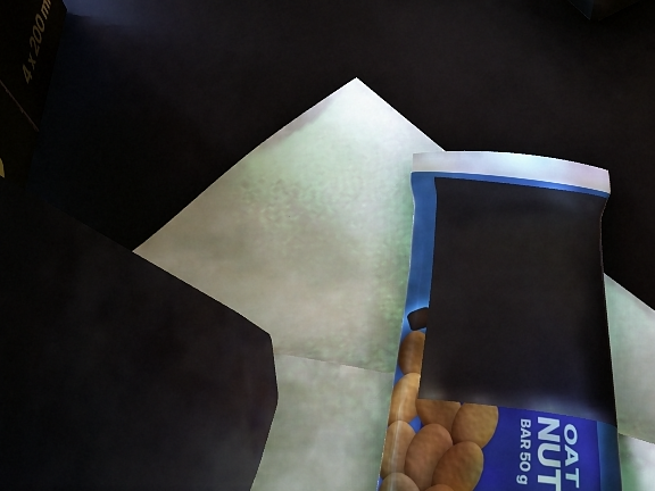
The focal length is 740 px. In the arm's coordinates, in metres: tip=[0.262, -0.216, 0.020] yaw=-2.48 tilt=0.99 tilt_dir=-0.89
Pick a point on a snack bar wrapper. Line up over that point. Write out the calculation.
Snack bar wrapper: pixel (500, 384)
Going straight down, the gripper lands at: (505, 433)
Error right in the picture ≈ -0.001 m
Error up in the picture ≈ 0.010 m
Picture right, in the arm's axes = (cos(yaw), sin(yaw)) = (cos(-2.48), sin(-2.48)) = (-0.789, -0.614)
Picture up, in the arm's axes = (-sin(yaw), cos(yaw)) = (0.614, -0.789)
Move = error right · picture right + error up · picture up = -0.001 · (-0.789, -0.614) + 0.010 · (0.614, -0.789) = (0.007, -0.007) m
Goal = tip + move = (0.262, -0.216) + (0.007, -0.007) = (0.269, -0.223) m
Distance to move = √(0.007² + (-0.007)²) = 0.010 m
Lined up to begin with (within 0.02 m)? 0.010 < 0.02, so yes
